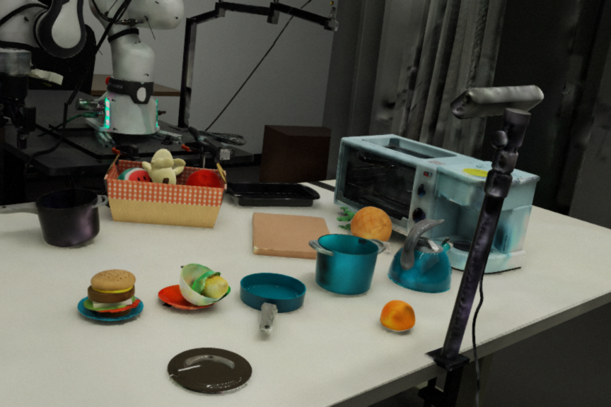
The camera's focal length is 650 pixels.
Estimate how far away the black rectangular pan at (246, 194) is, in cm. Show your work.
Actual size ≈ 24.5 cm
Edge pixels: (228, 193), (319, 195)
Apparent size = √((319 - 228)² + (195 - 193)²) = 91 px
Distance from the camera = focal length · actual size / apparent size = 650 · 24.5 / 91 = 175.0 cm
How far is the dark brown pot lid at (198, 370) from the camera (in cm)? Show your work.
Actual size ≈ 11.3 cm
Edge pixels: (167, 370), (252, 370)
Apparent size = 252 - 167 = 85 px
Distance from the camera = focal length · actual size / apparent size = 650 · 11.3 / 85 = 86.4 cm
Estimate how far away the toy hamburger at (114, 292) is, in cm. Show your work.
Actual size ≈ 7.6 cm
Edge pixels: (87, 299), (134, 288)
Apparent size = √((134 - 87)² + (299 - 288)²) = 48 px
Distance from the camera = focal length · actual size / apparent size = 650 · 7.6 / 48 = 102.9 cm
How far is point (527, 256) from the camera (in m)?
1.53
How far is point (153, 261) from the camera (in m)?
1.24
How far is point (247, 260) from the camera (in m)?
1.30
